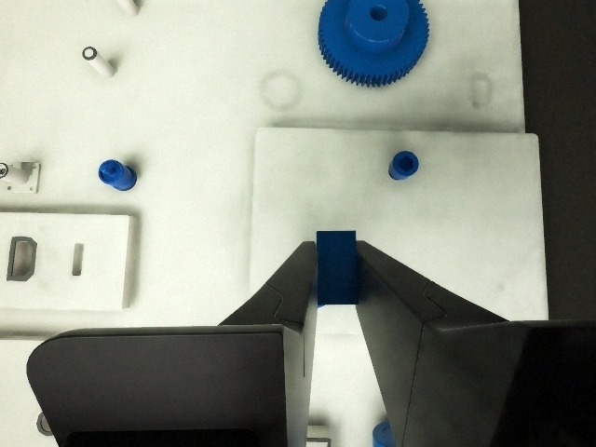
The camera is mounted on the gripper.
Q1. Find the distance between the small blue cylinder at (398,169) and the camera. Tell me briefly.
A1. About 16.7 cm.

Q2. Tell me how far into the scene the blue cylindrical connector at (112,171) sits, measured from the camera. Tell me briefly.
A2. Close to 17.9 cm.

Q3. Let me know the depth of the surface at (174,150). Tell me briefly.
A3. 19.7 cm or so.

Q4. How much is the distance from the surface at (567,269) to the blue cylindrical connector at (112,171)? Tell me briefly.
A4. roughly 25.4 cm

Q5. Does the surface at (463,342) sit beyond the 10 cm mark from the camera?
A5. No.

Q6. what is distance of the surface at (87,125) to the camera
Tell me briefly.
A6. 19.9 cm, roughly.

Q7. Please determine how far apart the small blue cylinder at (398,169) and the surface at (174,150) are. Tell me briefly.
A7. About 12.3 cm.

